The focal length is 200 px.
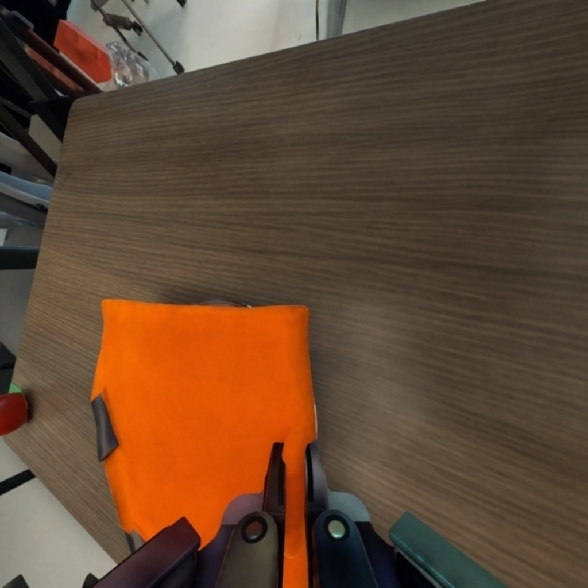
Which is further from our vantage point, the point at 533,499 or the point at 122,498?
the point at 122,498

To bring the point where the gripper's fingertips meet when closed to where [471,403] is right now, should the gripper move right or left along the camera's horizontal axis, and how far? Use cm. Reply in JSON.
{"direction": "right", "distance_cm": 9.0}

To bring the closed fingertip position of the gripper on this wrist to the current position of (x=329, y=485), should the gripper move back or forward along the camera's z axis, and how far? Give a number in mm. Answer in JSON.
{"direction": "forward", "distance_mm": 27}

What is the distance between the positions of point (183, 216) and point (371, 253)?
0.16m

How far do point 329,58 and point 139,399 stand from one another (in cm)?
25.4

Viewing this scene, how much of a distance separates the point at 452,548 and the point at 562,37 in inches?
8.54

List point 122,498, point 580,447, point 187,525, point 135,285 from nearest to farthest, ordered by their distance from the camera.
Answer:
point 187,525 → point 580,447 → point 122,498 → point 135,285

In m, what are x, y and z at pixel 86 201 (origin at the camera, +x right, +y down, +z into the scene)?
(-0.240, -0.108, 0.230)

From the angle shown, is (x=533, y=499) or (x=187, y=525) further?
(x=533, y=499)

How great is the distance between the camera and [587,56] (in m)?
0.10

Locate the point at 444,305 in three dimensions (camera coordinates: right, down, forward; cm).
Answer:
(8.2, 0.6, 10.8)

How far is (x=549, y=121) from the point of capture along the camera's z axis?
9.8cm

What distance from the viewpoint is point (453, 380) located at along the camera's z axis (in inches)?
4.10

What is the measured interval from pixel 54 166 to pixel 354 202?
0.39 metres

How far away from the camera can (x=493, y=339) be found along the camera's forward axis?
100 millimetres

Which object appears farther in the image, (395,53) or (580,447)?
(395,53)

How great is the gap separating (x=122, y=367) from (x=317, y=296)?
13.3 cm

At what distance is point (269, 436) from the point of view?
91mm

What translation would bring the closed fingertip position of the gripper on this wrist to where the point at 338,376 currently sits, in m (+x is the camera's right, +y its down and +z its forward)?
(0.027, -0.028, 0.030)

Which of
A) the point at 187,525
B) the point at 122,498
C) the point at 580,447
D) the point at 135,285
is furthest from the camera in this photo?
the point at 135,285

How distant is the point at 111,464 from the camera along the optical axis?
0.12m

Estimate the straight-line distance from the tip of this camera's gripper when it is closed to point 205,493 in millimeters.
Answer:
45

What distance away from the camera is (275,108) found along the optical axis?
0.501 feet

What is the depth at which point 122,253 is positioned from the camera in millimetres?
202

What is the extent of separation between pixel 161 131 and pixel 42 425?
0.35 m

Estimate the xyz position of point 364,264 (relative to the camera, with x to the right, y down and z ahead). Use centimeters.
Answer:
(4.4, -1.8, 12.3)

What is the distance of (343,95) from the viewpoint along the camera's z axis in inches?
5.32
